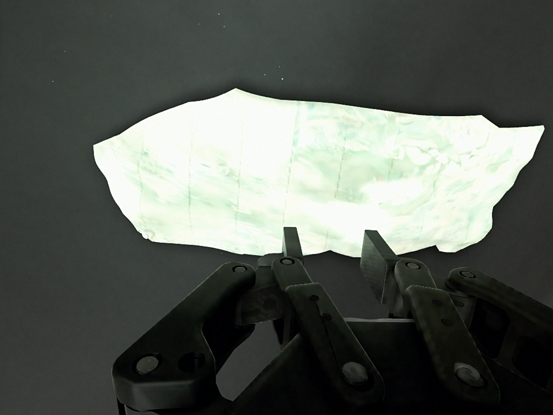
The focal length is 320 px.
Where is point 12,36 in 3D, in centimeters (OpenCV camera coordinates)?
(-18.4, -11.9, 22.0)

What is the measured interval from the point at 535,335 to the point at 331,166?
156 millimetres

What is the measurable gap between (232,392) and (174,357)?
31.0cm

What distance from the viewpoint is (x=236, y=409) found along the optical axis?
0.221 feet

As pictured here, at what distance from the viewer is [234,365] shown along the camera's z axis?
32.6cm

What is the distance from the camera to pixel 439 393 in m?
0.069

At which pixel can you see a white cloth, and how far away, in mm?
(241, 134), 225 mm

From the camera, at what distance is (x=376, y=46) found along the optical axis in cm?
22.2

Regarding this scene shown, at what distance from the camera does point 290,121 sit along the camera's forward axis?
0.222 meters

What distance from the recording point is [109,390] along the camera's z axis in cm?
33.9

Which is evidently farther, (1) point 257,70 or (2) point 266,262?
(1) point 257,70

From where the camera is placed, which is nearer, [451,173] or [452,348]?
[452,348]

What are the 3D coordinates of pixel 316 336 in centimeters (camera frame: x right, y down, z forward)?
(1.0, 3.2, 7.9)

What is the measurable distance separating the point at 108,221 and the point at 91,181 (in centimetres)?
3.6

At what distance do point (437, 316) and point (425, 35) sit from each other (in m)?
0.208

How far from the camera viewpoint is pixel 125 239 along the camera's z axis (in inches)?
10.85

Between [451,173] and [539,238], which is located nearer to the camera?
[451,173]

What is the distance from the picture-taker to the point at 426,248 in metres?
0.278
